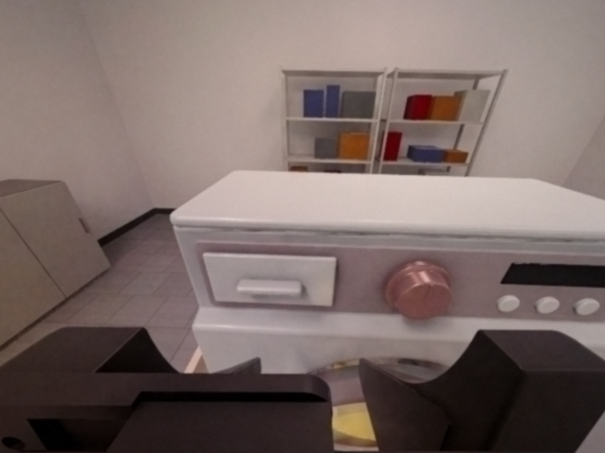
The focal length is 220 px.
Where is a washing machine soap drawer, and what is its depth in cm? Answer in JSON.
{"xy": [226, 272], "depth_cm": 16.8}
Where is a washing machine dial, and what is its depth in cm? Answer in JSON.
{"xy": [424, 287], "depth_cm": 15.0}
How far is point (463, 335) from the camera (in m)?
0.185
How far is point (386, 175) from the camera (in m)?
0.265
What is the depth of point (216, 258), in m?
0.162
